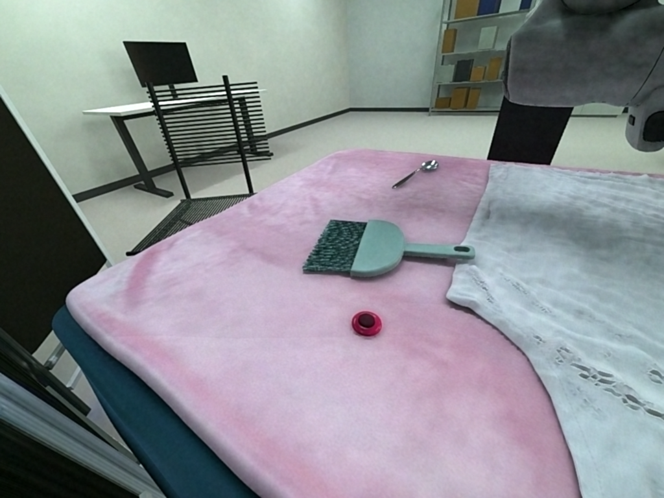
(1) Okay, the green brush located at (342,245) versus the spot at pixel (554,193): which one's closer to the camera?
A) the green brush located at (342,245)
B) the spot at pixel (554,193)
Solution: A)
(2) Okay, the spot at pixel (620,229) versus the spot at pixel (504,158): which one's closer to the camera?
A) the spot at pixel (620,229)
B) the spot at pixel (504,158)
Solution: A)
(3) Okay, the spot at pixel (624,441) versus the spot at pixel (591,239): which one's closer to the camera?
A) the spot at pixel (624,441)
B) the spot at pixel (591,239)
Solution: A)
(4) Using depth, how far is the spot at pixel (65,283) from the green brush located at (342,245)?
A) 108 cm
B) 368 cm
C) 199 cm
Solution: A)
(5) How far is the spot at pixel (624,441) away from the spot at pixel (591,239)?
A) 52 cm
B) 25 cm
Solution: B)
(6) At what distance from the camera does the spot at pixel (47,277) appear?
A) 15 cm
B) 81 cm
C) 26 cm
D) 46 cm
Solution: B)
